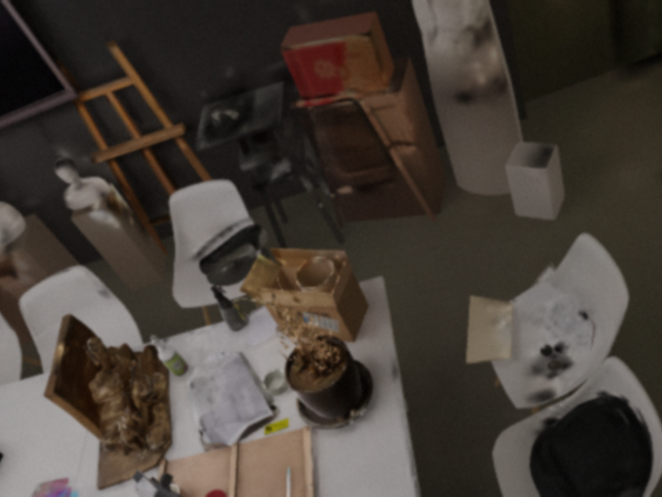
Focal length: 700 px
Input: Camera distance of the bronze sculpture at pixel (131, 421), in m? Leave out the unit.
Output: 2.44
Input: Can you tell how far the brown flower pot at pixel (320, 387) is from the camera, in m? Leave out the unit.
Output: 2.23
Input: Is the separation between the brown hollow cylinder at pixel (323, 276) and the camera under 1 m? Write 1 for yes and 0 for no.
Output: 0
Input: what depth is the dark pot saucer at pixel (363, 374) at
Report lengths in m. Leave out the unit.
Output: 2.42
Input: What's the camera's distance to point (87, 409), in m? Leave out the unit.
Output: 2.47
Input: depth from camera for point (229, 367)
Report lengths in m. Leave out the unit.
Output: 2.63
